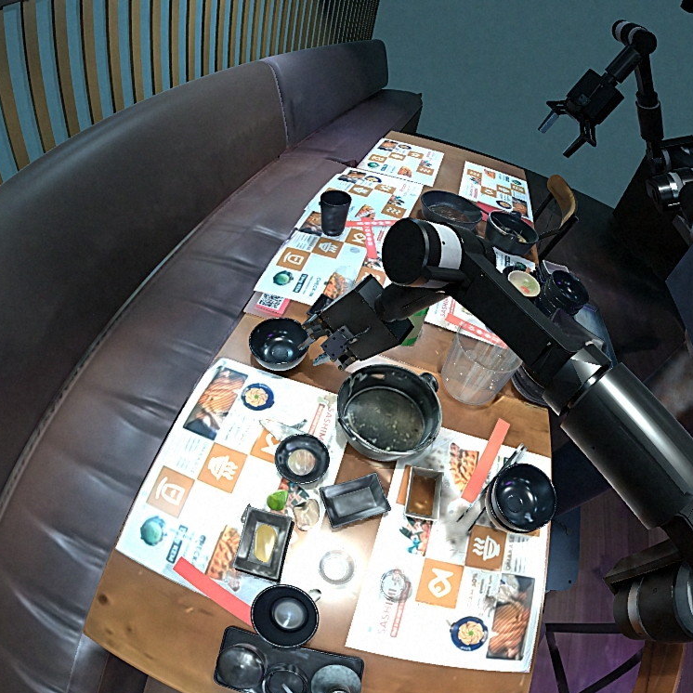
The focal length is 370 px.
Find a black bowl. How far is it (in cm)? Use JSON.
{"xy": [526, 495], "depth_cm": 57.9}
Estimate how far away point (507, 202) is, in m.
1.32
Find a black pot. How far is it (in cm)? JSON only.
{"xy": [390, 425], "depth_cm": 65.2}
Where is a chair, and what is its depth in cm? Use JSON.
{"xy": [568, 195], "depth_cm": 133.0}
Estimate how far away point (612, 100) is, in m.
0.55
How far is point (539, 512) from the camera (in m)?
0.55
